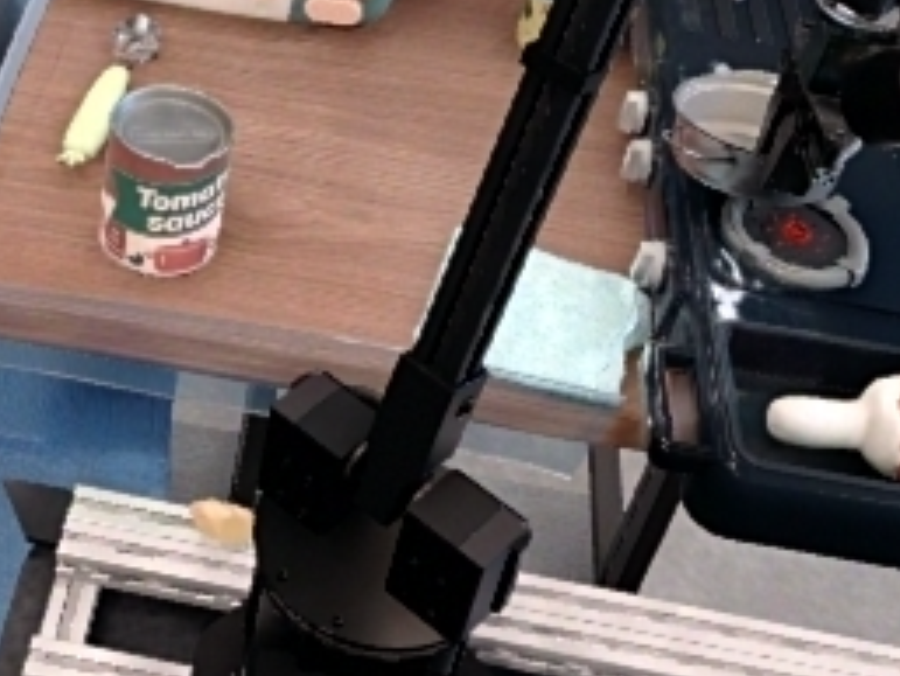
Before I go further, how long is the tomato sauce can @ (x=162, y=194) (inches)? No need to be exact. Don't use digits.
Four inches
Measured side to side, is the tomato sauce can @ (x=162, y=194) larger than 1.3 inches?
Yes
